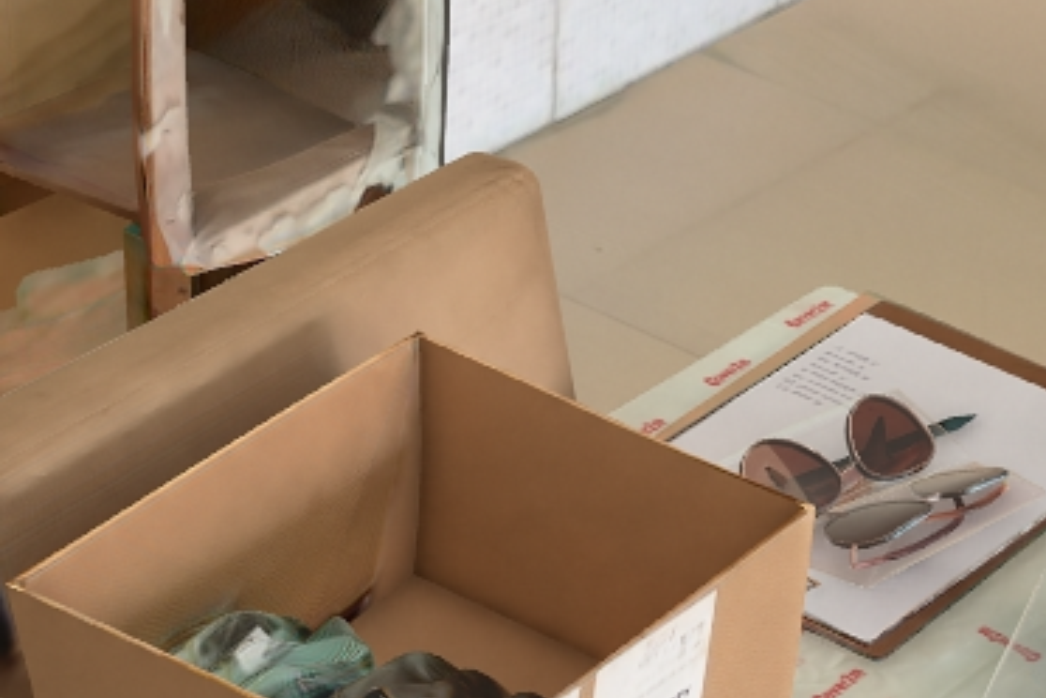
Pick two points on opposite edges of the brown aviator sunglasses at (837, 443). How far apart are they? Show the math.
Actual span ≈ 5.7 cm
Edges: (826, 411), (858, 498)
Apparent span = √((858 − 826)² + (498 − 411)²) = 93 px
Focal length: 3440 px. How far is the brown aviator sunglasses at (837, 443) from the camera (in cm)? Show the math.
Distance = focal length × actual span / apparent span = 3440 × 5.7 / 93 = 210.8 cm
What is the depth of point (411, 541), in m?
1.912
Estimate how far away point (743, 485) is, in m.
1.766
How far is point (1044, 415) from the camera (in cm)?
213.6
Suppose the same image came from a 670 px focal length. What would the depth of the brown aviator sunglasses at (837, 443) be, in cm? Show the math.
Distance = focal length × actual span / apparent span = 670 × 5.7 / 93 = 41.1 cm
